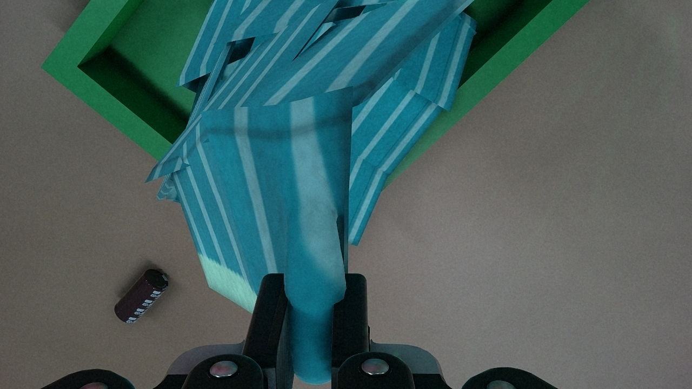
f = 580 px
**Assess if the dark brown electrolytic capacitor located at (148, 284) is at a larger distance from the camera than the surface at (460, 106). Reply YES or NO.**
YES.

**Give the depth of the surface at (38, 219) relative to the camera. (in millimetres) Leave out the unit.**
624

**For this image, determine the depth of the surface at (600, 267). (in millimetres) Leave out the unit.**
650

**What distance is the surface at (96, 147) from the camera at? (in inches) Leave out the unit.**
23.2

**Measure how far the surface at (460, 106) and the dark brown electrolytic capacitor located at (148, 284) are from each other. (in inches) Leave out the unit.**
14.8

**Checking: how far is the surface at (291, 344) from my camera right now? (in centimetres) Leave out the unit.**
12.3

